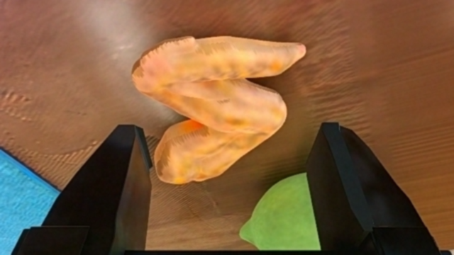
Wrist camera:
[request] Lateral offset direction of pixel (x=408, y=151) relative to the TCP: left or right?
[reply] right
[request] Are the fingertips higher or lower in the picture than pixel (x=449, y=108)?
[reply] lower
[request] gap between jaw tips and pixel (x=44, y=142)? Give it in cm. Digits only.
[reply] 8
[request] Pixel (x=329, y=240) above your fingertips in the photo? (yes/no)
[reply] no
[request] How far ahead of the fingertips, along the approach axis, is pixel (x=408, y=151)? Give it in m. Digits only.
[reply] 0.02
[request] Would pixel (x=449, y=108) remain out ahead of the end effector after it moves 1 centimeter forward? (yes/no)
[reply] yes
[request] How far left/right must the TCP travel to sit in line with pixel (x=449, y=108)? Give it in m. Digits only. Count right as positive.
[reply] 0.09
